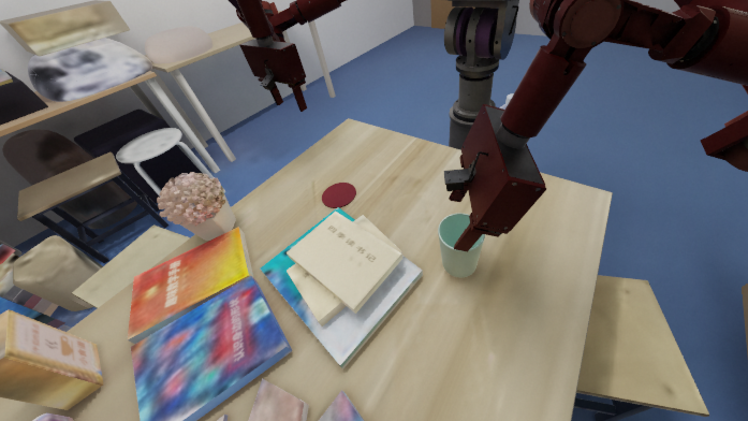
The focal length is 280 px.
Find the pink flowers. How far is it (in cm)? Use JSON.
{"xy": [199, 199], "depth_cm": 56.9}
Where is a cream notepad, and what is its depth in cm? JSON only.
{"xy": [347, 255], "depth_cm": 52.6}
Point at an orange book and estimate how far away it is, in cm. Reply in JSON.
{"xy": [188, 287], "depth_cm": 55.0}
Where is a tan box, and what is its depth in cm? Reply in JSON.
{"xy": [12, 367], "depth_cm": 36.8}
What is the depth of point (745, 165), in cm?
40.2
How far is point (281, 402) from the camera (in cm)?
40.3
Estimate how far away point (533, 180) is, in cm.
29.7
